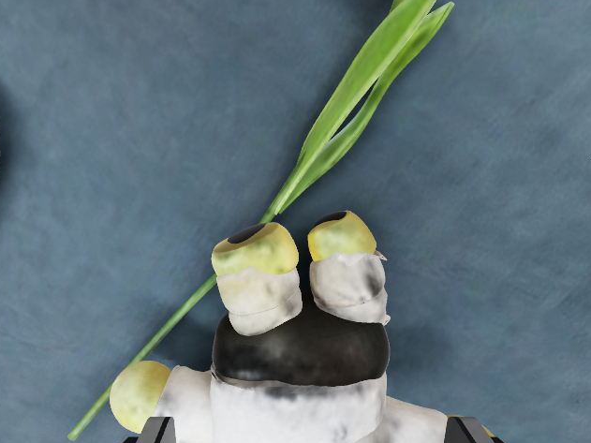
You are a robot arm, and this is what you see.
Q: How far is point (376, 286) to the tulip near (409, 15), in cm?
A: ~10.1 cm
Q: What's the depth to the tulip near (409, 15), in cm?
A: ~12.6 cm
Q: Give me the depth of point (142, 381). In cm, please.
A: ~15.1 cm
